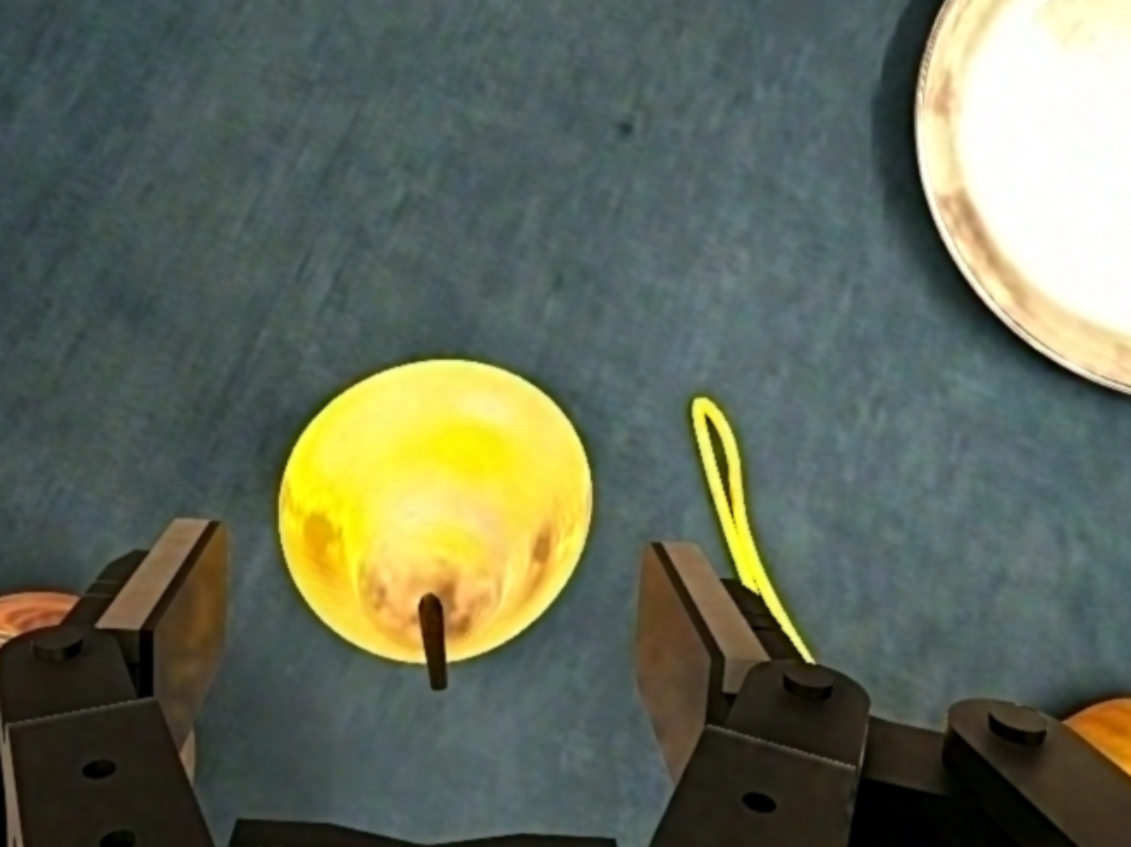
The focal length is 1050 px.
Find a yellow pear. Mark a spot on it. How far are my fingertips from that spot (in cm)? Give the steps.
Where the fingertips would meet: at (431, 598), depth ≈ 15.2 cm
Yellow pear: at (455, 472), depth ≈ 19.9 cm
Ahead = object depth − fingertip depth = 19.9 − 15.2 = 4.7 cm
Right of the fingertips ≈ 0.5 cm
Down from the fingertips ≈ -1.1 cm
Total distance = √(ahead² + right² + down²) = √(4.7² + 0.5² + (-1.1)²) = 4.9 cm
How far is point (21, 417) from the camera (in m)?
0.274
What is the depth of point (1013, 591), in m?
0.268
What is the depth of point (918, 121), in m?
0.265
